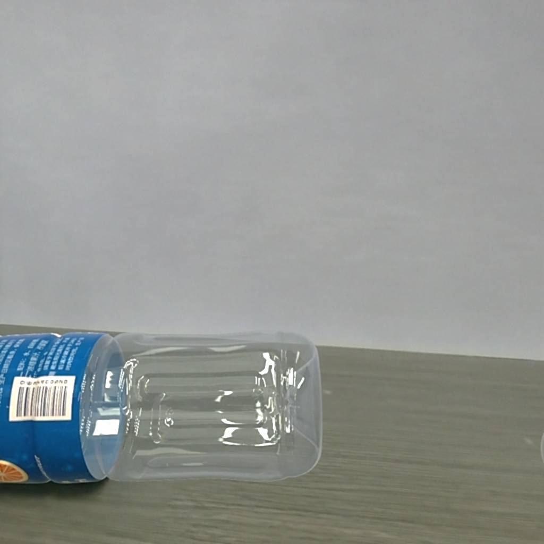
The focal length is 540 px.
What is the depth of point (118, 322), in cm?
45.8
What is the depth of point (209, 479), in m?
0.242
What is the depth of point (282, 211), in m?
0.410
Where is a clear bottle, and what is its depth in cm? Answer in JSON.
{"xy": [272, 408], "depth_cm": 21.1}
